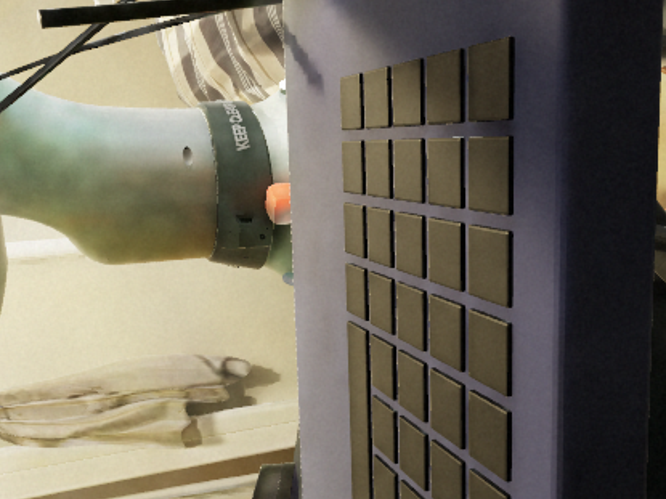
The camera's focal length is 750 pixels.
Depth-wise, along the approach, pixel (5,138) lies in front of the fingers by 30cm.
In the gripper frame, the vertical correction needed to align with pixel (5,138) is 7cm up.
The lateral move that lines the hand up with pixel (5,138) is 23cm to the left.
